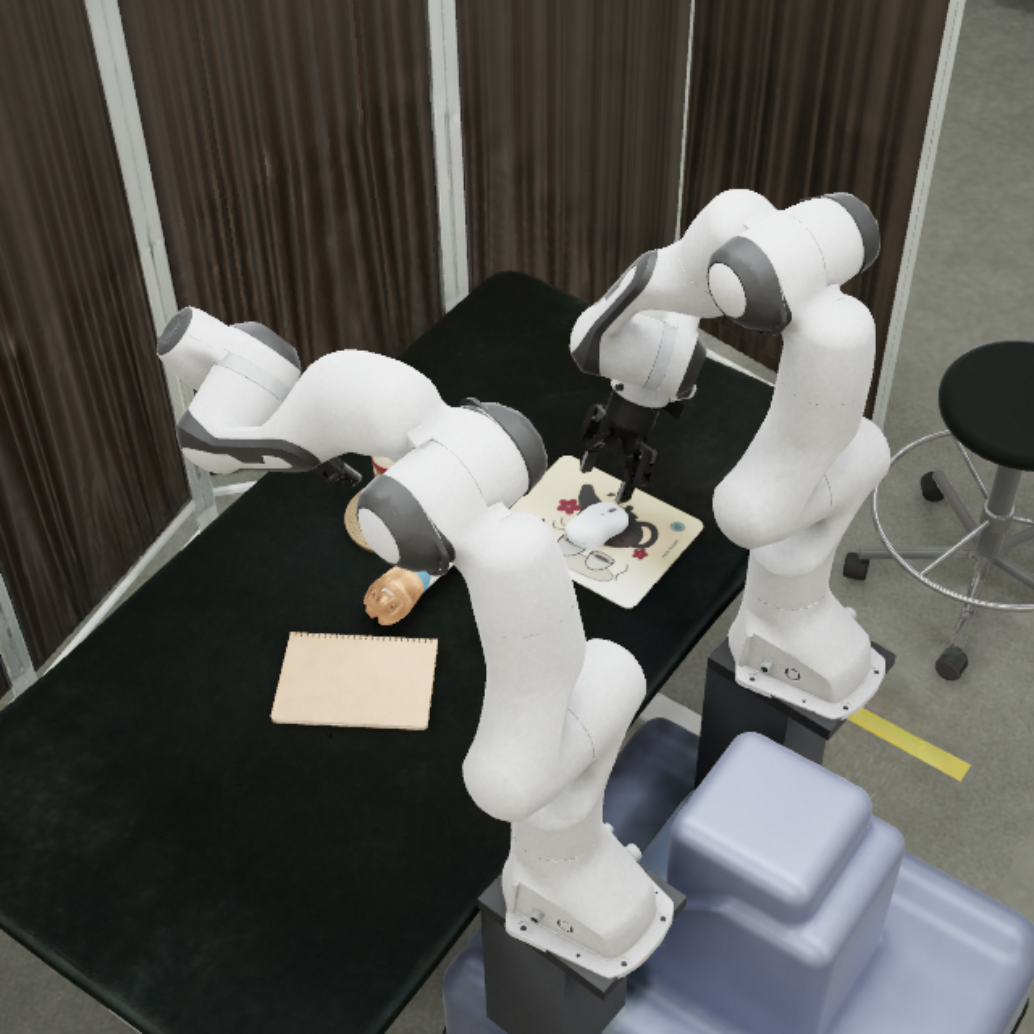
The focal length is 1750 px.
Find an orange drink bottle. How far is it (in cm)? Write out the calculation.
Pixel: (401, 598)
Edges: (381, 575), (414, 604)
Apparent size = √((414 - 381)² + (604 - 575)²) = 44 px
Actual size ≈ 6.3 cm
Depth = focal length · actual size / apparent size = 1750 · 6.3 / 44 = 250.6 cm
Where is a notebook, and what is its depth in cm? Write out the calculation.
Pixel: (322, 697)
Edges: (279, 677), (432, 684)
Apparent size = √((432 - 279)² + (684 - 677)²) = 153 px
Actual size ≈ 21.8 cm
Depth = focal length · actual size / apparent size = 1750 · 21.8 / 153 = 249.3 cm
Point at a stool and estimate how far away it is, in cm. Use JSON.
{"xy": [989, 396], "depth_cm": 315.2}
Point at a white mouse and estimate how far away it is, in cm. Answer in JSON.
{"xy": [598, 525], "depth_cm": 262.4}
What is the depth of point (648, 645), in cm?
250.9
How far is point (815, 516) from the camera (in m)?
2.206
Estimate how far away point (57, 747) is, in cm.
240.3
